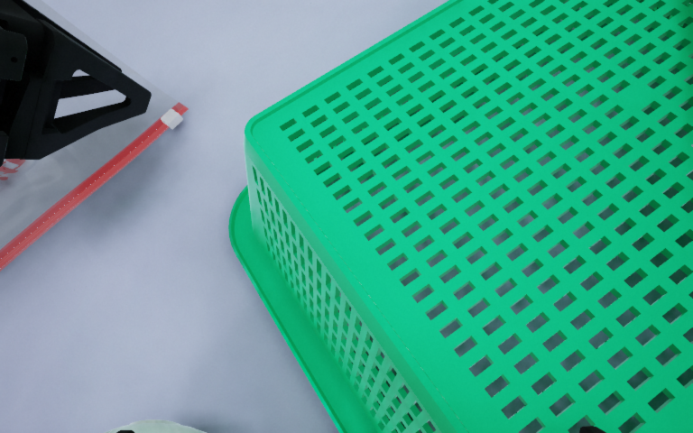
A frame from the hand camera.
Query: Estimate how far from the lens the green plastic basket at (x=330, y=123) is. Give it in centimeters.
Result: 19.2 centimeters
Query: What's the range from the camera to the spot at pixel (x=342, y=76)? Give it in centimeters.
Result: 20.4 centimeters
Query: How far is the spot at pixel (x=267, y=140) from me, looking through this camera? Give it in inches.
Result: 7.6 inches
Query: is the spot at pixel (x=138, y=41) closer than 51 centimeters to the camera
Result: yes
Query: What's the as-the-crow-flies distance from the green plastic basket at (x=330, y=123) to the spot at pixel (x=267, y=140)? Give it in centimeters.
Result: 2.8 centimeters
